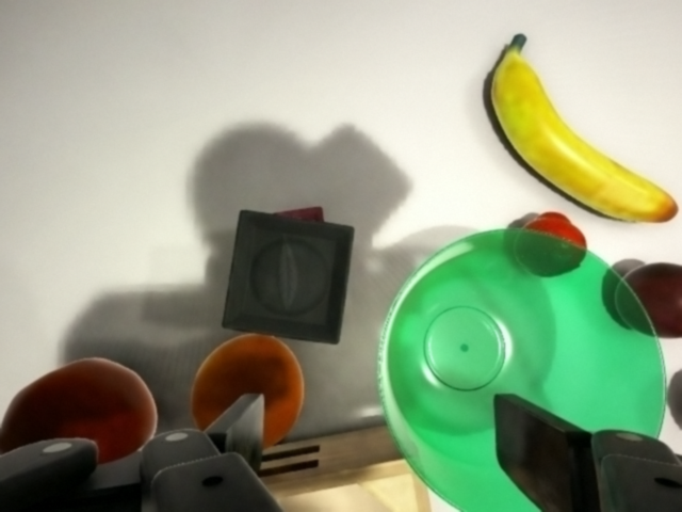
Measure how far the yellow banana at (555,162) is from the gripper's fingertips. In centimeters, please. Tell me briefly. Approximately 23.3 centimetres.
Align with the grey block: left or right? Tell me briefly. Left!
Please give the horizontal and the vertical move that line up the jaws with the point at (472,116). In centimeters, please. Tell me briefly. Translate 9.9 centimetres right and 19.6 centimetres up.
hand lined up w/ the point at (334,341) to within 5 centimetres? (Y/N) Y
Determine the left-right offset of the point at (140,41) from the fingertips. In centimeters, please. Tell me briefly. Around 18.3 centimetres left.
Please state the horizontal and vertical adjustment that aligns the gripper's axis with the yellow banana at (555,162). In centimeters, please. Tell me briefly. Go 14.7 centimetres right and 14.3 centimetres up.
